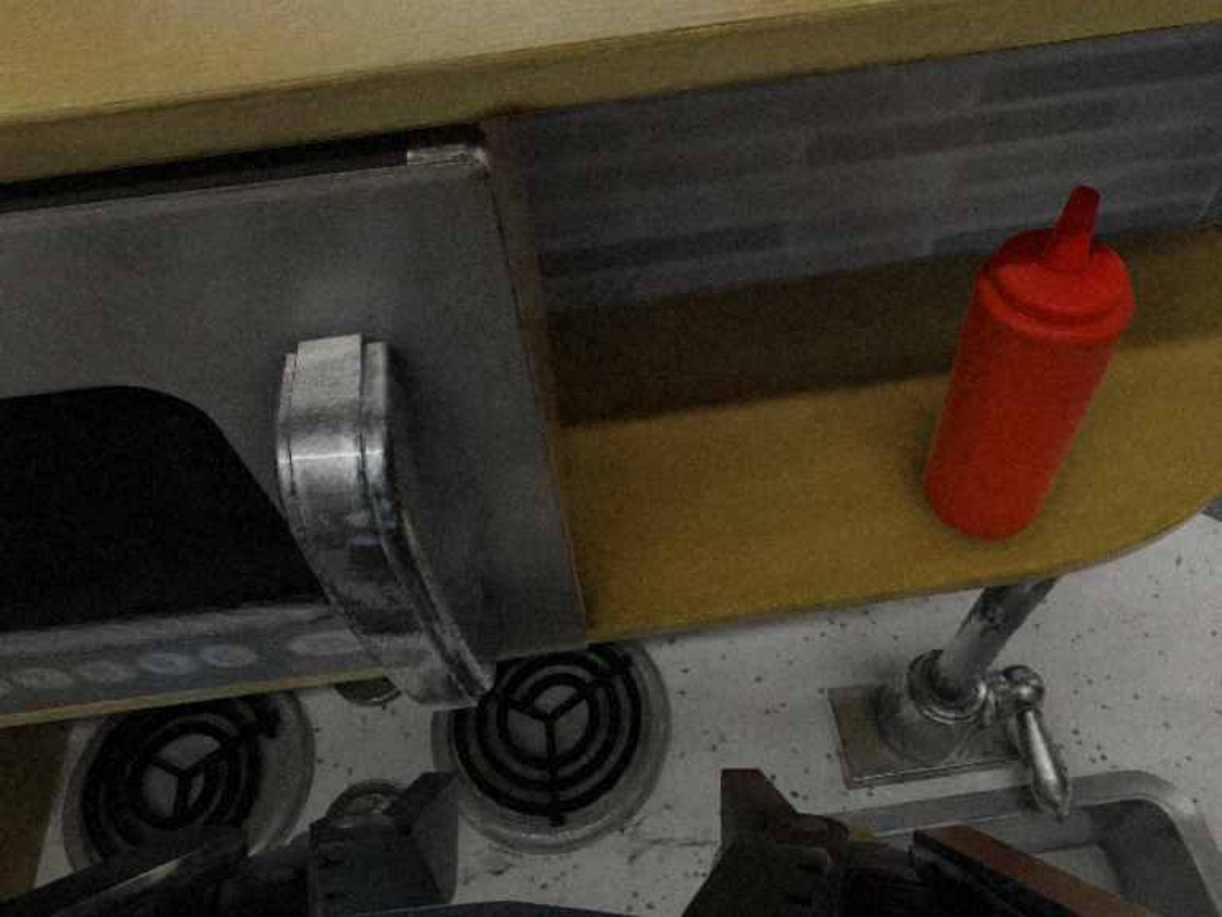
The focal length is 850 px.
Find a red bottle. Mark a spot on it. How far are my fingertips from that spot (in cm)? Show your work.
Where the fingertips would meet: pixel (588, 831), depth ~ 16.3 cm
Red bottle: pixel (1049, 373), depth ~ 20.0 cm
Forward = object depth - fingertip depth = 20.0 - 16.3 = 3.7 cm
Right of the fingertips ~ 10.7 cm
Down from the fingertips ~ -9.1 cm
Straight-line distance = sqrt(forward**2 + right**2 + down**2) = sqrt(3.7**2 + 10.7**2 + (-9.1)**2) = 14.5 cm
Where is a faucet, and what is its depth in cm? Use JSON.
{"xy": [977, 639], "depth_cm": 35.1}
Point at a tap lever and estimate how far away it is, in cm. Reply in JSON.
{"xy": [1055, 796], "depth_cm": 41.4}
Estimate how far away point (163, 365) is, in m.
0.14
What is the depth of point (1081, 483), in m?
0.27
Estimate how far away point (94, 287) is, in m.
0.13
